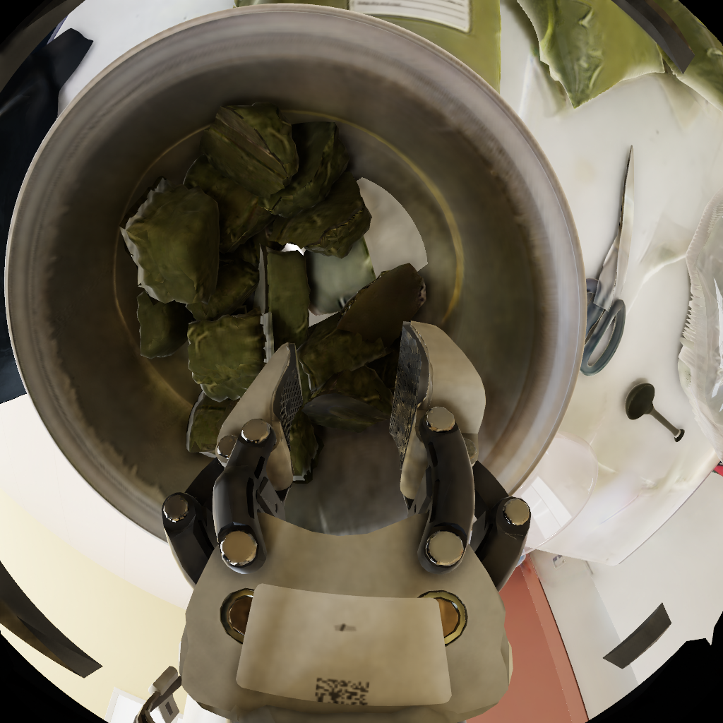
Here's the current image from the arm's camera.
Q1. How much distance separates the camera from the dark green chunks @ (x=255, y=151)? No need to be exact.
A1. 0.12 m

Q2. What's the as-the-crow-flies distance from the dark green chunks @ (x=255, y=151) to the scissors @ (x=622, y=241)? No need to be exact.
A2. 0.26 m

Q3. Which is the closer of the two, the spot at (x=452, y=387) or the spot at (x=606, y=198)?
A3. the spot at (x=452, y=387)

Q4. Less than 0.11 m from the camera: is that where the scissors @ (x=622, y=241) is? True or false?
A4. false

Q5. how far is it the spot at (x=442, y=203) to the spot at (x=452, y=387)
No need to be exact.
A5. 0.12 m

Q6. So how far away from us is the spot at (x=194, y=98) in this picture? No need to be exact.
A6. 0.09 m

